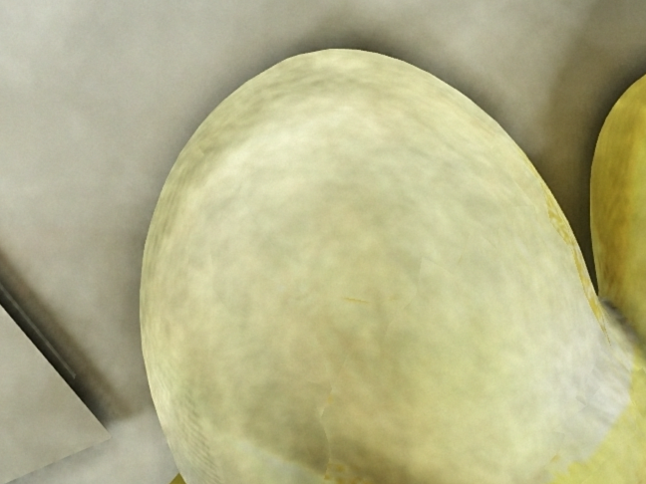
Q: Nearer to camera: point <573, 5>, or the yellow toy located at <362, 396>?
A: The yellow toy located at <362, 396> is nearer the lens.
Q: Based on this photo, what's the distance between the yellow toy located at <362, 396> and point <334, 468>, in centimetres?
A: That's roughly 0.7 cm.
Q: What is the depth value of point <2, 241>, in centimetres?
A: Around 13.0 cm.
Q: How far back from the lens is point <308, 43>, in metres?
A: 0.117 m from the camera.
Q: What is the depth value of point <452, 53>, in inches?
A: That's 4.7 in.
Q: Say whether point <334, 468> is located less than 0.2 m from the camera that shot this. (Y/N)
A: Y
